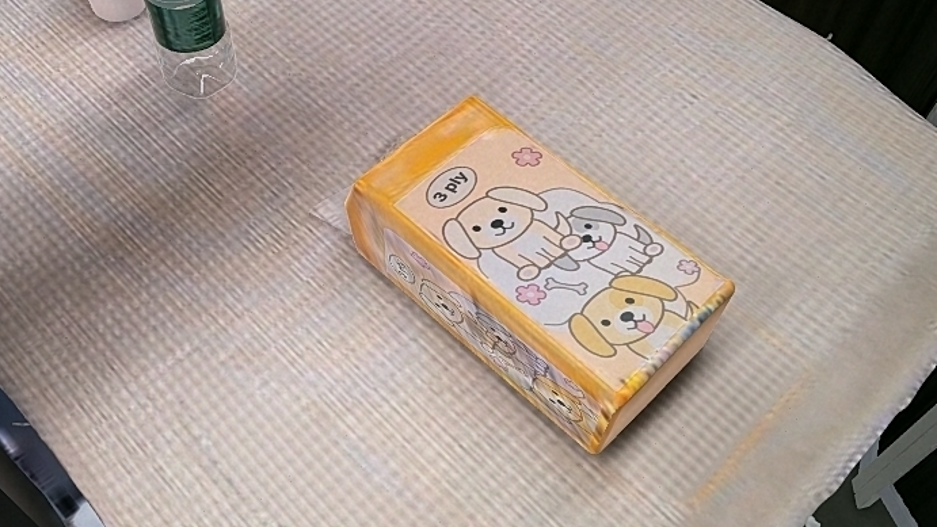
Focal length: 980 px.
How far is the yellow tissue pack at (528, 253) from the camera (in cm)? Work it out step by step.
True size ≈ 25.6 cm
Endpoints: (397, 140), (673, 377)
Apparent size = √((673 − 397)² + (377 − 140)²) = 364 px
Distance = focal length × true size / apparent size = 980 × 25.6 / 364 = 68.9 cm
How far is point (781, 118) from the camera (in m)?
0.850
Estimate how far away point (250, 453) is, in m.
0.685
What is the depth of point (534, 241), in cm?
66.9
